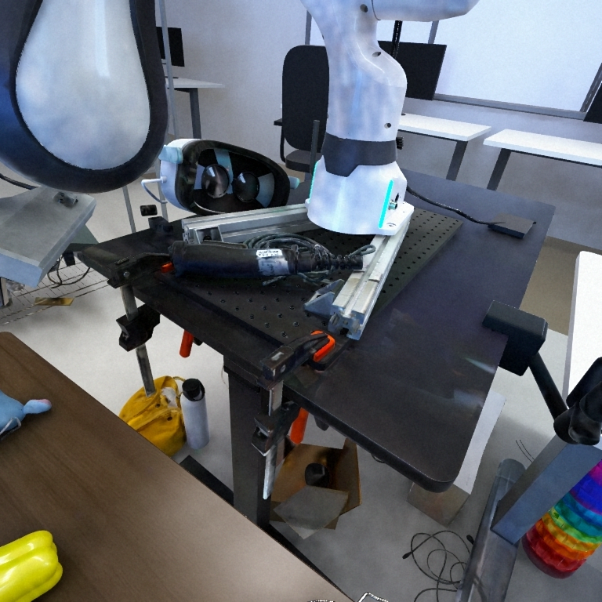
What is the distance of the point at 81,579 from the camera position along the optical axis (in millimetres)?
282

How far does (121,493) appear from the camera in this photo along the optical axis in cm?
33.8

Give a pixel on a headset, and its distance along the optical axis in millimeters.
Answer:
(237,188), 620 millimeters

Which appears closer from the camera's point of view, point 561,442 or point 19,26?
point 19,26

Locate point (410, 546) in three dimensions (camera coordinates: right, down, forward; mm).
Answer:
(294, 661, 945)

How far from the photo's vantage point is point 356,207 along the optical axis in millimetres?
555

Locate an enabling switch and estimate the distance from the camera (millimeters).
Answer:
[257, 259], 463 millimeters

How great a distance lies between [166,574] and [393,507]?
91.1cm

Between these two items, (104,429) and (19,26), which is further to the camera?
(104,429)

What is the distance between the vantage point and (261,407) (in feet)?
1.88

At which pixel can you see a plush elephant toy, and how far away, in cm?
[12, 418], 37.0 cm

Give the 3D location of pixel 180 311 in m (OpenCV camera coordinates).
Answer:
(-0.156, 0.014, 0.455)

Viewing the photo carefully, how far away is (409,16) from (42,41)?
448 mm

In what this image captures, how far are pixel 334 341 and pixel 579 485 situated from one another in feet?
2.63

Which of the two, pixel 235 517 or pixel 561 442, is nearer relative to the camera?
pixel 235 517

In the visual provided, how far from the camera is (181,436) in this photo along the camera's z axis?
1.08 meters

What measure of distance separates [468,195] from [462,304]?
0.63 m

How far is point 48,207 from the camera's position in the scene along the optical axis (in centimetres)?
28.6

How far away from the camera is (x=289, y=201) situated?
2.764 ft

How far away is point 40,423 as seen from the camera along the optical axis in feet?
1.28
